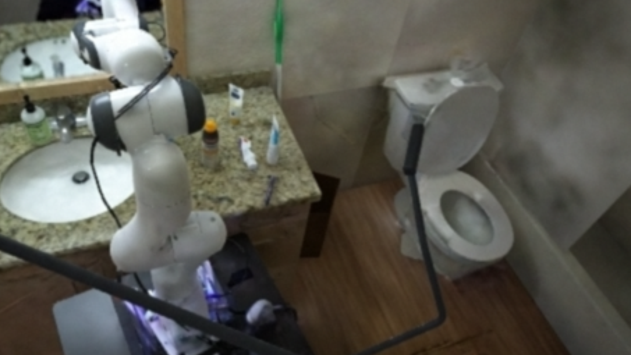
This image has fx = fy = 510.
What's the depth of the green handled stick at (280, 29) in this frame?
Answer:
about 1.75 m
What is the depth value of the spray can at (212, 144)?
Answer:
about 1.57 m
Which one is farther, camera-wise: the toilet lid at (458, 145) or the white squeeze tube at (234, 102)?
Answer:
the toilet lid
Which is farther from the spot the photo was taken from, the green soap bottle at (38, 132) or the spot at (438, 145)?
Answer:
the spot at (438, 145)
Does the spot at (22, 290) fall at a range of less than 0.71 m from the camera? Write 1 for yes and 0 for no.
Answer:
0
Compute the norm of the vector from the white squeeze tube at (234, 102) to the spray can at (212, 144).
Answer:
about 0.23 m
How far is the spot at (286, 269) from where the picture was taken?
Answer:
about 2.04 m
